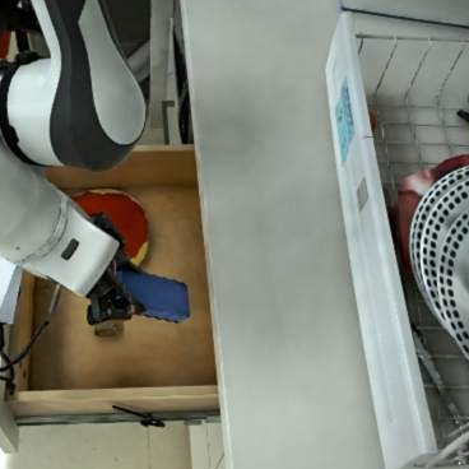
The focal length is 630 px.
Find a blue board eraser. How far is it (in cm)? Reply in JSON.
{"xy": [148, 287], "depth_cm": 80.1}
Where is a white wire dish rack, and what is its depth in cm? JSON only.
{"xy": [352, 157], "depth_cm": 73.5}
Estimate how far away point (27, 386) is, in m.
0.856
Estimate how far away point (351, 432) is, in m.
0.671
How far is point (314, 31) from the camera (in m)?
0.995
